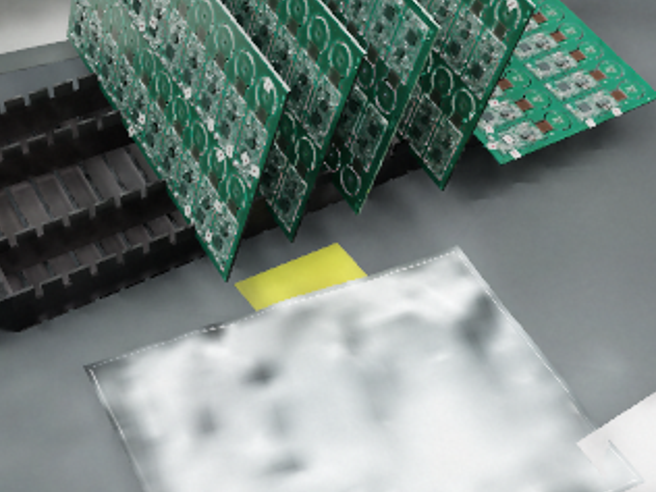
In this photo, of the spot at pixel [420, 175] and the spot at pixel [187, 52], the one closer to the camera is the spot at pixel [187, 52].
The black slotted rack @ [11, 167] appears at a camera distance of 60.2 cm.
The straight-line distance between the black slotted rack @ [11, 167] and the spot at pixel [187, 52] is 14.0 cm.
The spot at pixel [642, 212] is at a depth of 64.7 cm.
